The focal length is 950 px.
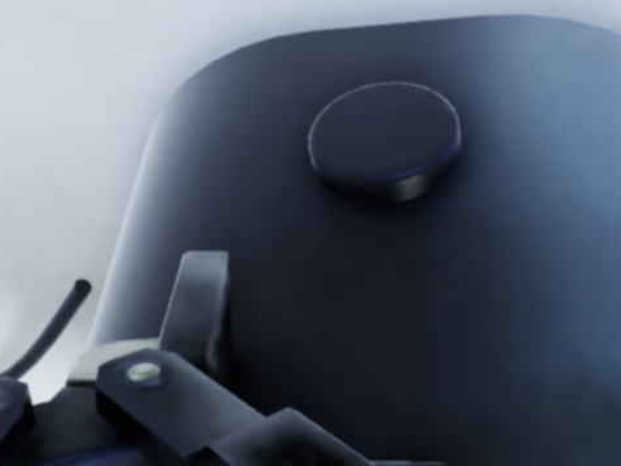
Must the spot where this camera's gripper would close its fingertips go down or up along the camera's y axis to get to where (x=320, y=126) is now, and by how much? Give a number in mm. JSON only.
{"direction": "up", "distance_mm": 29}

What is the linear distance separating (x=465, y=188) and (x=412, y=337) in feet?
0.116

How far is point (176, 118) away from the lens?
227 mm

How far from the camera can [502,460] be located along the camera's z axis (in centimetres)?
14.2

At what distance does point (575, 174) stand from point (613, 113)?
23 millimetres

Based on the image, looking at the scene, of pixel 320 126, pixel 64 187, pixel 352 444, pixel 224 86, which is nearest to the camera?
pixel 352 444

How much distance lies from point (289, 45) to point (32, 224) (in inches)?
4.81

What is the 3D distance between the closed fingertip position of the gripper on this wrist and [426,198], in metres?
0.017

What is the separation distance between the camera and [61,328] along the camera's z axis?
32.2 centimetres

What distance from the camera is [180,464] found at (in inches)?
3.92

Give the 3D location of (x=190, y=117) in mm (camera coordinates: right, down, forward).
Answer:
(-28, -27, 222)

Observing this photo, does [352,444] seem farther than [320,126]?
No

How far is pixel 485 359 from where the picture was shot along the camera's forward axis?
0.154m

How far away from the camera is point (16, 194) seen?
0.291m

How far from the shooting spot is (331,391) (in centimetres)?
15.5

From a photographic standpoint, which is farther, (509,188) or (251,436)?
(509,188)

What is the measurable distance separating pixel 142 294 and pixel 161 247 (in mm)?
11

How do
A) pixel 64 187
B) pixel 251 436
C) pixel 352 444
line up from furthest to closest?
pixel 64 187 > pixel 352 444 > pixel 251 436

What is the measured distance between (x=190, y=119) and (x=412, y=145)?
0.063 m

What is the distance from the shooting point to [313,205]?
0.604 ft

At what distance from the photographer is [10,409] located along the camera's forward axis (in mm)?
107

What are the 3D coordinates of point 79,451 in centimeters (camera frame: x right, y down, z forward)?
(-2.7, 2.6, 11.1)

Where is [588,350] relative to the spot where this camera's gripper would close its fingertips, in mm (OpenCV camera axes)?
(16, 12, -19)

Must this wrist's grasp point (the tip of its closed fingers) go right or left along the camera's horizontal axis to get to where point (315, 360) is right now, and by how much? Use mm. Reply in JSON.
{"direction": "left", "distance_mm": 29}

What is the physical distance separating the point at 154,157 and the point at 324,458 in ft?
0.476

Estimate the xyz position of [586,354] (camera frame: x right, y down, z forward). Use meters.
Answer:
(0.045, 0.020, 0.154)
